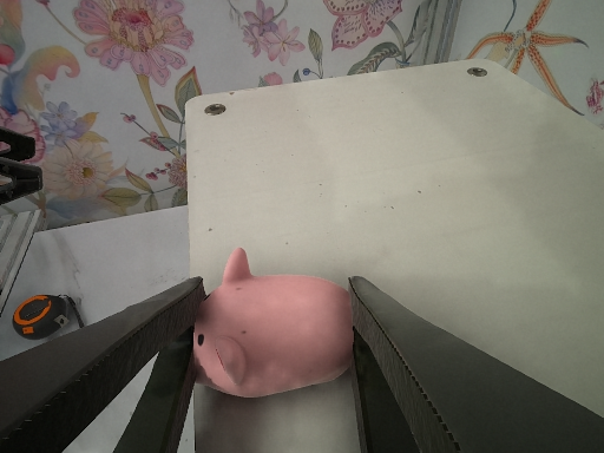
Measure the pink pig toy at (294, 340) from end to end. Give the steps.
Real size ≈ 3.8 cm
Endpoints: (198, 308), (350, 359)
Apparent size = sqrt((350 - 198)^2 + (359 - 308)^2) = 160 px
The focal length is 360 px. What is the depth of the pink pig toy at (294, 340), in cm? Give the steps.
Depth = focal length * real size / apparent size = 360 * 3.8 / 160 = 8.6 cm
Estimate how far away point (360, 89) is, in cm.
20.9
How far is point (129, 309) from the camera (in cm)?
6.7
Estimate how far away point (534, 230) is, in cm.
12.8
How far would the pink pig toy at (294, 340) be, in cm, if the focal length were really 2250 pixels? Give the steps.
Depth = focal length * real size / apparent size = 2250 * 3.8 / 160 = 53.4 cm
